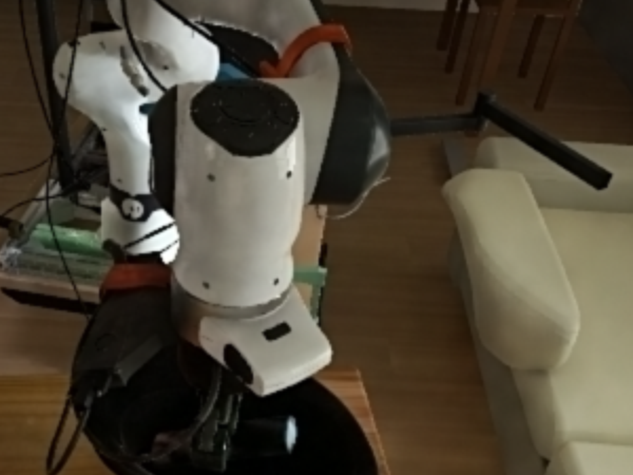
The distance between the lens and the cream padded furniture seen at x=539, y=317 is 1.76 metres.
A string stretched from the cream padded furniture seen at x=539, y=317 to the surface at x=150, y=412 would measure 1.22 metres.
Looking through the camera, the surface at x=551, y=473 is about 1.61 metres away.
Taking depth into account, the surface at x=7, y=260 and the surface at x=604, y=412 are 1.27 metres apart.
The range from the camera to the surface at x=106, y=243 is 0.63 metres.
